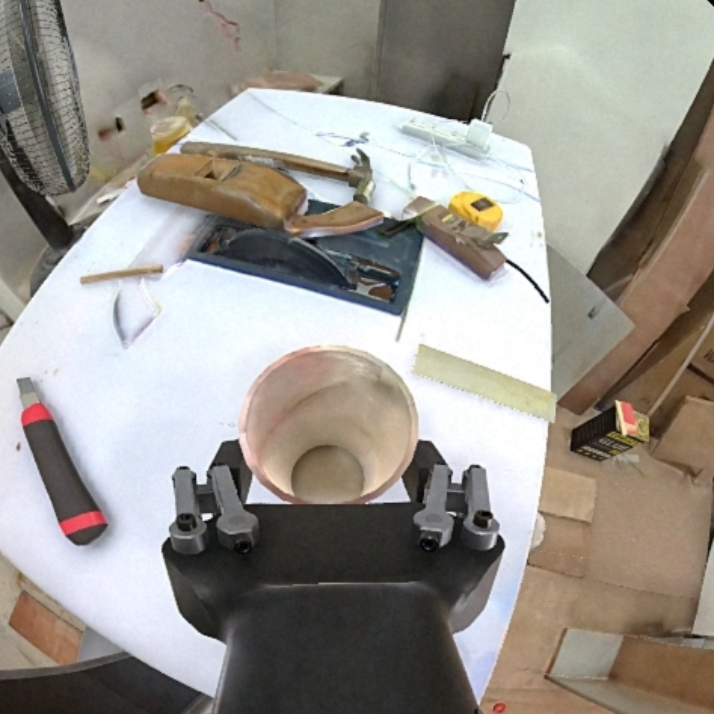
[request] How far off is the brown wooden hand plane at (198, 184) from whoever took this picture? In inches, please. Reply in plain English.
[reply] In camera coordinates, the brown wooden hand plane at (198, 184) has a depth of 14.6in.
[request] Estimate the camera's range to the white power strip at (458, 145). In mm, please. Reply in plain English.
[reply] The range from the camera to the white power strip at (458, 145) is 525mm.
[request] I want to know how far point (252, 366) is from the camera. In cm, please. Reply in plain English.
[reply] The estimated depth of point (252, 366) from the camera is 31.9cm.
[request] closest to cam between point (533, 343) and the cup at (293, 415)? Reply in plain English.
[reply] Of the cup at (293, 415) and point (533, 343), the one nearer the lens is the cup at (293, 415).
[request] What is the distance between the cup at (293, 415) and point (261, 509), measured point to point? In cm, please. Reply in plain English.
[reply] The actual distance between the cup at (293, 415) and point (261, 509) is close to 10.5cm.
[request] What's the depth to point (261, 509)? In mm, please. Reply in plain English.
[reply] From where the picture was taken, point (261, 509) is about 102mm away.
